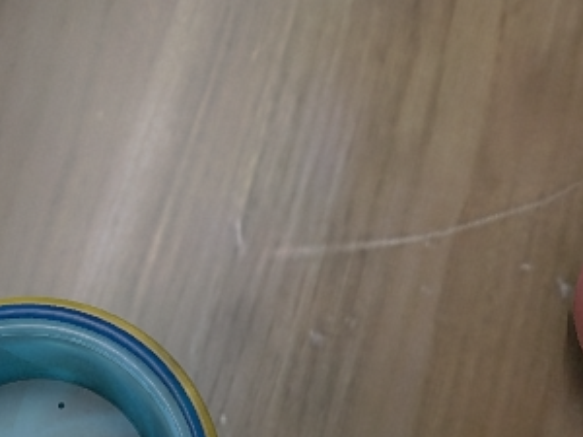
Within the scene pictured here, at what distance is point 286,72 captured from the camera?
13.31 inches

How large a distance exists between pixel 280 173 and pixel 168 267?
0.041m

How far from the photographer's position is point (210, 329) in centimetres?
31.9

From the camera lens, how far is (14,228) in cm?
31.9

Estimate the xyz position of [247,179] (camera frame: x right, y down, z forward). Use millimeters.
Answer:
(-12, -11, 330)

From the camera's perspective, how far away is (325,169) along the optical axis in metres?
0.333

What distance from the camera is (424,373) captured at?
12.72 inches

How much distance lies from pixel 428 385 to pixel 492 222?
5.1 centimetres

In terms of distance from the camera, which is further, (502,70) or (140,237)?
(502,70)

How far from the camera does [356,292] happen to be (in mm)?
326

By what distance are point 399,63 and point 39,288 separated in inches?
4.80

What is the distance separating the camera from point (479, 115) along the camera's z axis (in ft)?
1.123

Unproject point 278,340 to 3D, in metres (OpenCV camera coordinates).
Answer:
(-0.003, 0.033, 0.320)

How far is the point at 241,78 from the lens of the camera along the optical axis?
33.6cm

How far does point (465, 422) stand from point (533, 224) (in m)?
0.061

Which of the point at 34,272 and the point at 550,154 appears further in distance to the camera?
the point at 550,154

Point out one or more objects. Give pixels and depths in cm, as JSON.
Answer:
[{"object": "dark blue container", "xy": [32, 307], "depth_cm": 26.1}]
